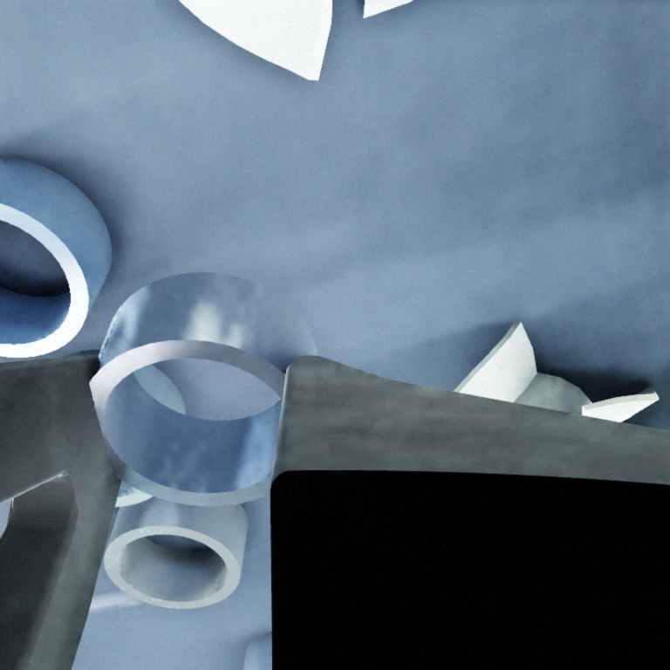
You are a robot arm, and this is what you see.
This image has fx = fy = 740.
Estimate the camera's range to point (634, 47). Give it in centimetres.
8.5 centimetres

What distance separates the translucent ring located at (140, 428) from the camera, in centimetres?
8.3 centimetres

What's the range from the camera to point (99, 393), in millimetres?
72 millimetres

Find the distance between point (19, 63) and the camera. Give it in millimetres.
87 millimetres

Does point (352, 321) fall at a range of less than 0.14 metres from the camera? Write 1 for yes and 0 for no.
1

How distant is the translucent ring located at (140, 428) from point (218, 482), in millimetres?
11 millimetres

